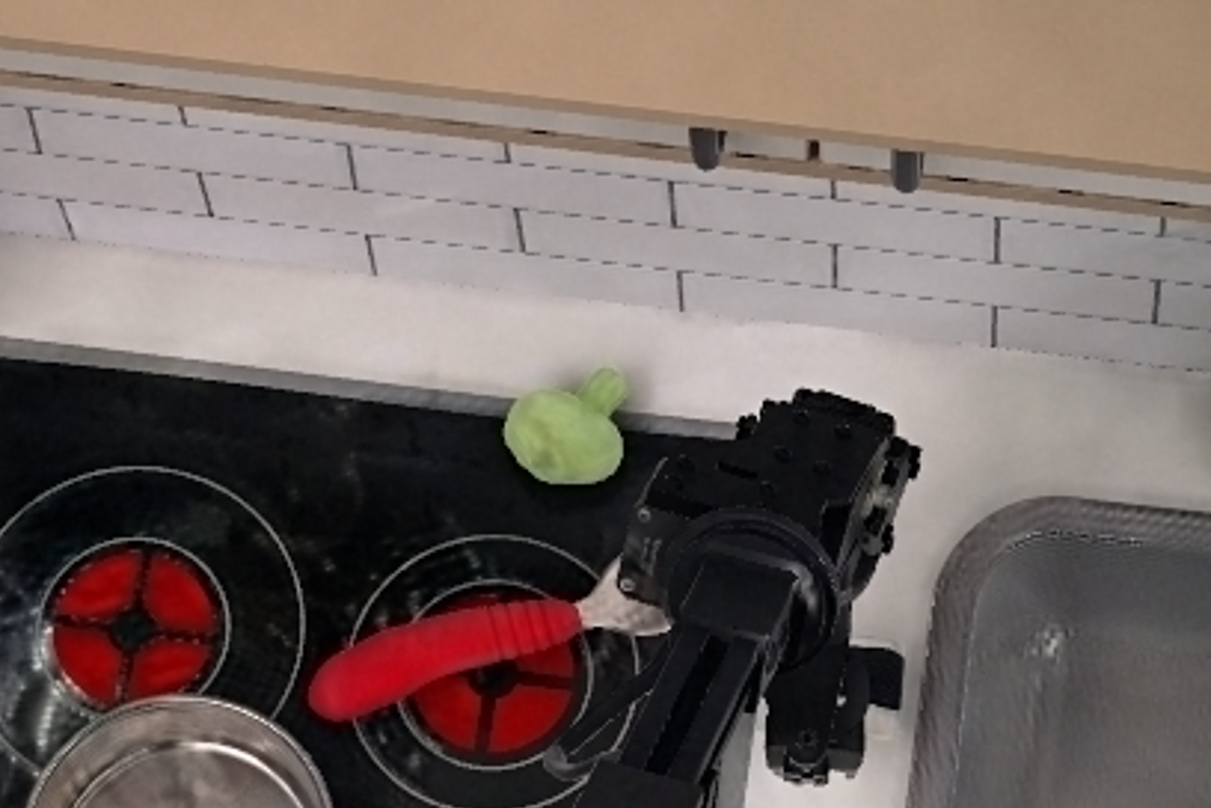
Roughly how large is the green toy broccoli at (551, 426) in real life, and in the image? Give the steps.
Actual size ≈ 3.4 cm
Edges: (505, 426), (613, 426)
Size in pixels = 613 - 505 = 108 px
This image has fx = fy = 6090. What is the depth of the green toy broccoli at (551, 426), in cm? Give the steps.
Depth = focal length × actual size / size in pixels = 6090 × 3.4 / 108 = 191.7 cm
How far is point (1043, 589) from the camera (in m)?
1.94
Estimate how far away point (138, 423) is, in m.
1.94
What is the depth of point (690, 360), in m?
1.93
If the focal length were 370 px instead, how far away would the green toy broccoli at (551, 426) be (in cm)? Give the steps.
Depth = focal length × actual size / size in pixels = 370 × 3.4 / 108 = 11.6 cm
